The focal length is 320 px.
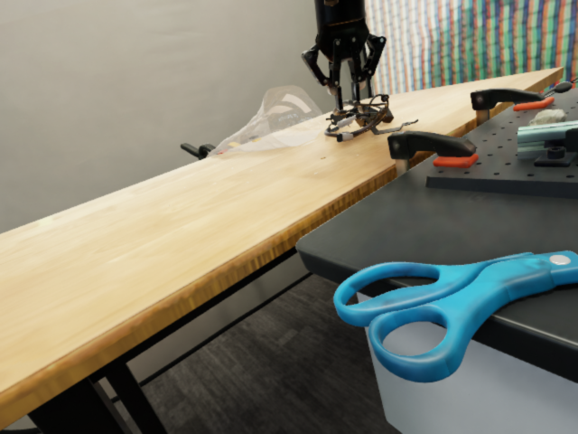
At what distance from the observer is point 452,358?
0.455 feet

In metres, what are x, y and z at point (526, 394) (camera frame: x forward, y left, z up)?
(0.196, -0.145, -0.108)

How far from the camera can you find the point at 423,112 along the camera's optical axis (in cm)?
69.4

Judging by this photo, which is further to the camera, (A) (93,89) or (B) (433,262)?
(A) (93,89)

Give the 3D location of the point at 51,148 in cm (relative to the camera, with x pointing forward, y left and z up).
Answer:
(92.2, 68.3, 19.6)

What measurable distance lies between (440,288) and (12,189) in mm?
1113

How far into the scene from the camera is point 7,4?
2.717 feet

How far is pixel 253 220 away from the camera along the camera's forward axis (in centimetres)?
36.3

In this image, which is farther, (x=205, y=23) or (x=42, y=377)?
(x=205, y=23)

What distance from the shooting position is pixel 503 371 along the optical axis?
0.662 ft

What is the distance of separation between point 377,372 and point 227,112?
1.080 m

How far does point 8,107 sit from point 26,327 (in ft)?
2.896

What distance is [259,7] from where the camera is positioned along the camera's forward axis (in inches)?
47.65

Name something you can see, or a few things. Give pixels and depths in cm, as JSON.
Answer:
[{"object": "black cable assembly", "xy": [354, 103], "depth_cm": 52.0}, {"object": "blue scissors", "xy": [508, 275], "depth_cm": 17.1}, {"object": "clear plastic bag", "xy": [275, 120], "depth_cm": 85.9}]

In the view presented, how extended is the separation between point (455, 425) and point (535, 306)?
16.3 cm

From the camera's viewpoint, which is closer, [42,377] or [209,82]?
[42,377]

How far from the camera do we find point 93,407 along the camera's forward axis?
0.286m

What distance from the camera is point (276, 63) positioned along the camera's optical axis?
128.5cm
